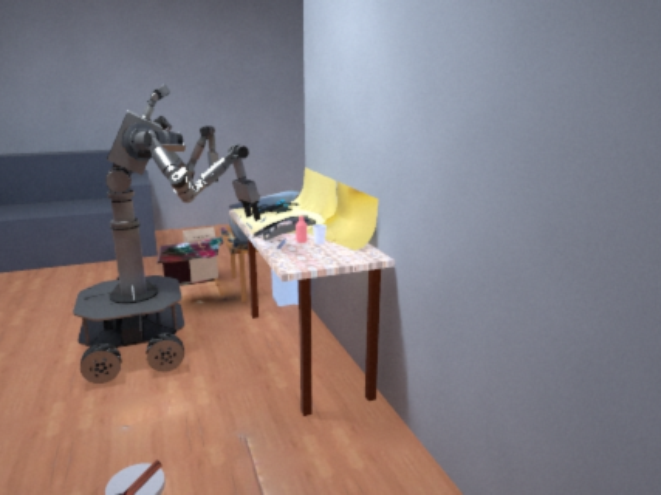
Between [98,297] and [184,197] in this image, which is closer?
[184,197]

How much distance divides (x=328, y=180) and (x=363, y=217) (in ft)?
1.517

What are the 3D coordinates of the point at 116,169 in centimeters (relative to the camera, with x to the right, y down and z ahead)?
(-104.6, -38.3, 233.1)

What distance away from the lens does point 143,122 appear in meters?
2.217

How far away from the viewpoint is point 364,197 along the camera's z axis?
219.9 centimetres

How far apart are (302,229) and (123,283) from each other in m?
1.040

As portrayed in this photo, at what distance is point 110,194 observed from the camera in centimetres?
234.6

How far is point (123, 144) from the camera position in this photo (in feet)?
6.921

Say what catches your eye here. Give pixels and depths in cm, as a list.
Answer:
- wooden chair (232, 251): 307.3 cm
- yellow backdrop sheet (324, 203): 267.0 cm
- black curved shell (288, 225): 235.7 cm

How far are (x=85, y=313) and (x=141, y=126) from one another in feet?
3.159

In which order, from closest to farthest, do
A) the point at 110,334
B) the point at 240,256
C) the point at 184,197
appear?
the point at 184,197
the point at 110,334
the point at 240,256

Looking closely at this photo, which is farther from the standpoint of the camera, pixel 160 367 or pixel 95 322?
pixel 95 322

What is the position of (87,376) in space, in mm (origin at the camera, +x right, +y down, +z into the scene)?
(-1153, 613, 2254)

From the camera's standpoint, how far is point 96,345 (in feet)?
7.508

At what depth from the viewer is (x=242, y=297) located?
10.650 feet

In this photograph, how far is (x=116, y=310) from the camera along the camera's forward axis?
2.381 meters

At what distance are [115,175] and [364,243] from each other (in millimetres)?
1245

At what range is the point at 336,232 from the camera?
2.348 m
